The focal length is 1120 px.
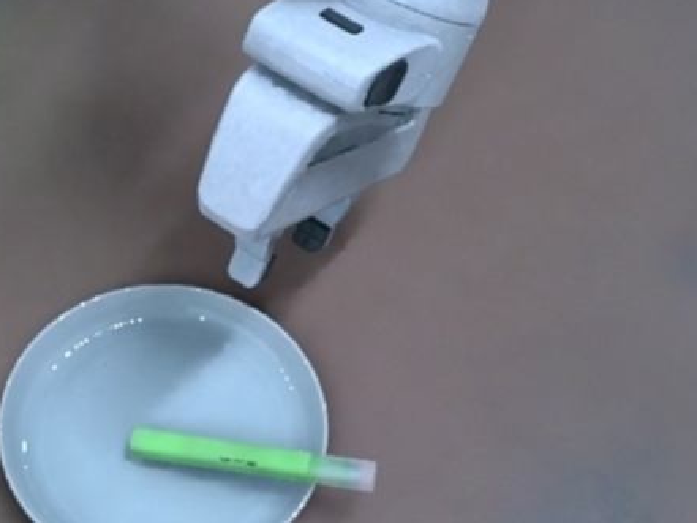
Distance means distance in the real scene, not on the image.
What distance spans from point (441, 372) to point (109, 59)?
34.0cm

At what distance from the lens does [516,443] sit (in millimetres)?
669

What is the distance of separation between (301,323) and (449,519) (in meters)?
0.152

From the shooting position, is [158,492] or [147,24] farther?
[147,24]

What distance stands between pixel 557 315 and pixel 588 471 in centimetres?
11.1

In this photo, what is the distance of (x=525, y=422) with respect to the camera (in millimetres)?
679

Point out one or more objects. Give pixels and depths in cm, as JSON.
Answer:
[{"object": "green marker", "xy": [157, 446], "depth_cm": 60.9}]

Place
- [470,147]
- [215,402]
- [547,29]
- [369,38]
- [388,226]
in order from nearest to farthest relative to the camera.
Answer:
[369,38] < [215,402] < [388,226] < [470,147] < [547,29]

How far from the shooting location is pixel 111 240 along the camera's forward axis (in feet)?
2.346

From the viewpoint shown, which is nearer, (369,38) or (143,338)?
(369,38)

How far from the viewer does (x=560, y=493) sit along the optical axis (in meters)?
0.653

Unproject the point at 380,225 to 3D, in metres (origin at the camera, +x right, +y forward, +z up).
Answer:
(0.021, 0.755, 0.024)

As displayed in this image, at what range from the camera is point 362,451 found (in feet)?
2.135

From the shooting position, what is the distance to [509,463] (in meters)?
0.660

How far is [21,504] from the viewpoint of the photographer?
0.575m

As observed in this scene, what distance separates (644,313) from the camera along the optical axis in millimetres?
742

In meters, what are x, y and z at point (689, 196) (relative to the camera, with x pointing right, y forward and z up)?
(0.240, 0.812, 0.045)
